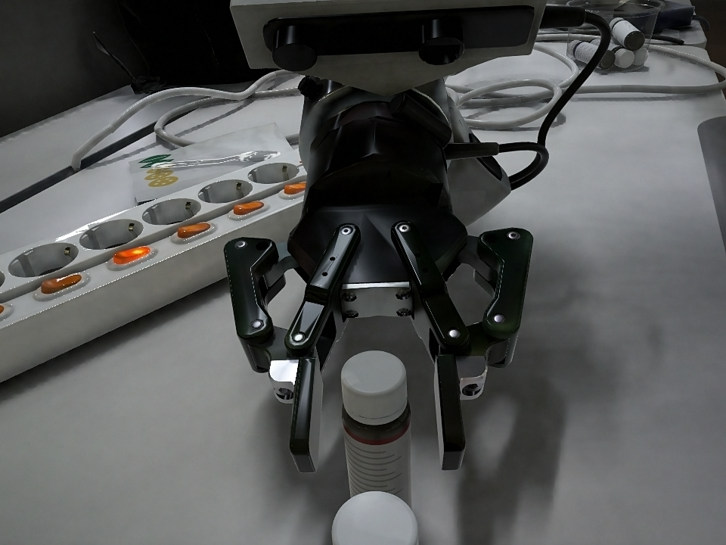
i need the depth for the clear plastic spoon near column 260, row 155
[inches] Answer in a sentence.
The estimated depth of the clear plastic spoon near column 260, row 155 from the camera is 21.0 inches.
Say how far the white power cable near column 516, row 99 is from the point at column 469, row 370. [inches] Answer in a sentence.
Measured in 3D, the distance from the white power cable near column 516, row 99 to the point at column 469, row 370 is 20.1 inches.
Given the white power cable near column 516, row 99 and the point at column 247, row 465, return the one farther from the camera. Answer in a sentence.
When the white power cable near column 516, row 99 and the point at column 247, row 465 are compared by camera distance, the farther is the white power cable near column 516, row 99.
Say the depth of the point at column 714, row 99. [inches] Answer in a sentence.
The distance between the lens and the point at column 714, row 99 is 24.9 inches.
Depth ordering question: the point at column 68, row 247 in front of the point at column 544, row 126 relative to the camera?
No
